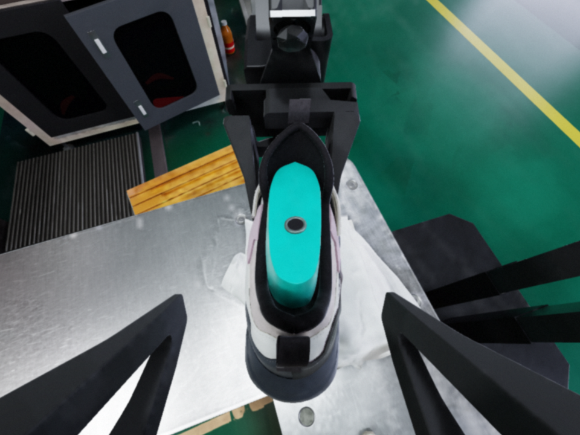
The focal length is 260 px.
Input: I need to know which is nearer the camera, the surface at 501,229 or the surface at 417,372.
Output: The surface at 417,372.
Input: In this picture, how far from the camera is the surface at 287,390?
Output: ~18.1cm.
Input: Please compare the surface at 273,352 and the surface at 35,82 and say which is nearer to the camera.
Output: The surface at 273,352.
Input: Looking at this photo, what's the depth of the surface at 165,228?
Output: ~41.0cm.
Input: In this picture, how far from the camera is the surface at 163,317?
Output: ~8.6cm.
